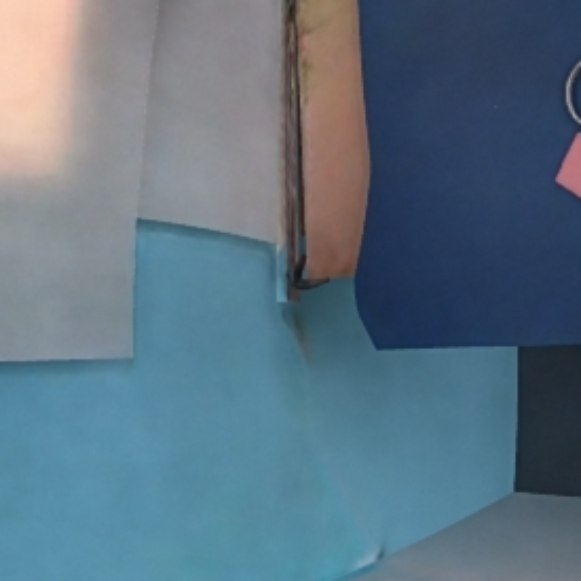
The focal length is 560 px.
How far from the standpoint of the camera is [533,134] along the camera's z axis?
479mm

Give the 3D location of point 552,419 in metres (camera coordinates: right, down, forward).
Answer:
(0.595, 0.281, 1.156)

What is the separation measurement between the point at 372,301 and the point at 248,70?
0.34 meters

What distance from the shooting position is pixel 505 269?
48.7cm

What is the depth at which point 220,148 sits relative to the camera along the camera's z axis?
2.110 feet

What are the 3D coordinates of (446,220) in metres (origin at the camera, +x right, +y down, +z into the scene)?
(0.153, -0.071, 0.538)

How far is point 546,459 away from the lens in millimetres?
1154

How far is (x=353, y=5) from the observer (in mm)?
654

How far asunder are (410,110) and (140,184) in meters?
0.30

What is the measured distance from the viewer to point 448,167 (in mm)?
543

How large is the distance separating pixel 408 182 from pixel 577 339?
240 mm

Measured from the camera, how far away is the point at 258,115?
69.0cm

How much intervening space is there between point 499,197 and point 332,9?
0.36 meters

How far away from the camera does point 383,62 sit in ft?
2.01

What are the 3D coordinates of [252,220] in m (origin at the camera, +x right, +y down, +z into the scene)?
(-0.045, -0.084, 0.669)

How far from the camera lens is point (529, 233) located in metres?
0.47

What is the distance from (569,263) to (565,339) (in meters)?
0.07

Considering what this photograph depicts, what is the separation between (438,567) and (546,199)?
58.7cm
